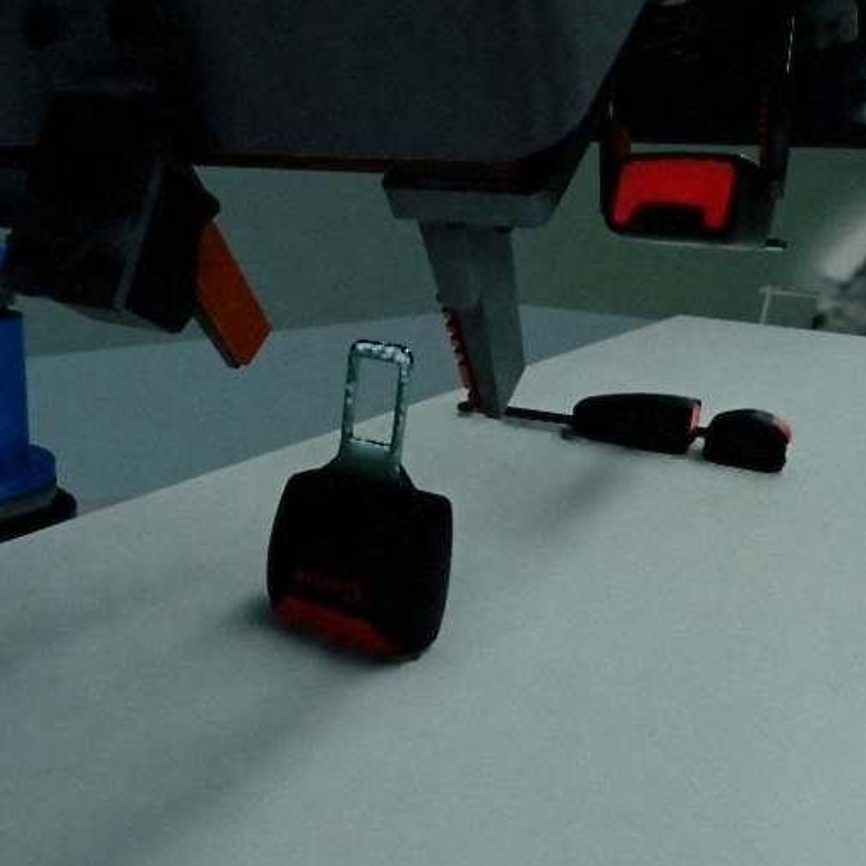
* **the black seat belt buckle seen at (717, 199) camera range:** 30.7 cm
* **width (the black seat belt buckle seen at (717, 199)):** 3.4 cm
